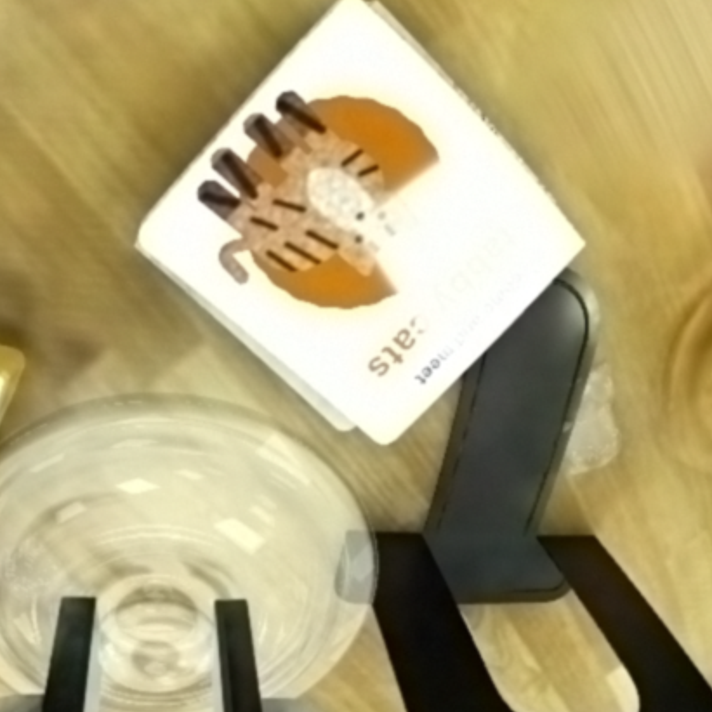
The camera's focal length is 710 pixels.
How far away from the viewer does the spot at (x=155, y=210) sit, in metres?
~0.177 metres
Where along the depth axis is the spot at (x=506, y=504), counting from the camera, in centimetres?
~28.4 centimetres
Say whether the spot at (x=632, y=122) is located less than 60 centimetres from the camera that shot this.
yes
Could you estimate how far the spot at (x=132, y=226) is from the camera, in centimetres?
~21.4 centimetres
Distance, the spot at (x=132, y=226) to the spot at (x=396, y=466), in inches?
~5.1 inches
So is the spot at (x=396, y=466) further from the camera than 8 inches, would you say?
yes
